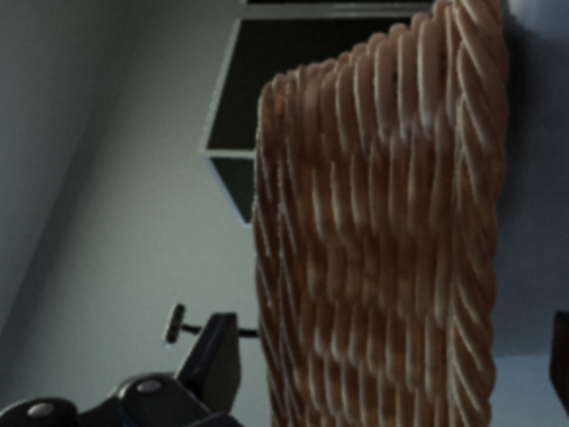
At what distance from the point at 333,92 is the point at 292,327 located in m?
0.066

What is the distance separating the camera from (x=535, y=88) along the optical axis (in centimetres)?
12.2

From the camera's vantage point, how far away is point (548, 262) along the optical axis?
0.625ft

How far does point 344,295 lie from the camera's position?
0.157 metres

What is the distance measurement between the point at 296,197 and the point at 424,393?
0.200 feet

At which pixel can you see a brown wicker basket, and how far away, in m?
(391, 121), 0.135 m

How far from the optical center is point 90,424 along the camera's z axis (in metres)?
0.120

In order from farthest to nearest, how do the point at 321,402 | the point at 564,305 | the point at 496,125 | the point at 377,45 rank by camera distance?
the point at 564,305 > the point at 321,402 > the point at 377,45 > the point at 496,125

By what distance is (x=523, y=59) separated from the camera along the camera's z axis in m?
0.118

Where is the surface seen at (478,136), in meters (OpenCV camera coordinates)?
(0.040, -0.016, 0.117)

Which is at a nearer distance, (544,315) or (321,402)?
(321,402)

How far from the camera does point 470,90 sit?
115mm

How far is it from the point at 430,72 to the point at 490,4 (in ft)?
0.062

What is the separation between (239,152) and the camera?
208.9cm

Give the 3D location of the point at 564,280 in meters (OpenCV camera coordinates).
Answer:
(0.101, 0.024, 0.199)

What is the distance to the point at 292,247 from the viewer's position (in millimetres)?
159

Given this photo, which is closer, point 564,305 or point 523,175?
point 523,175

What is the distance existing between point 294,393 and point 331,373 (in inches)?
0.59
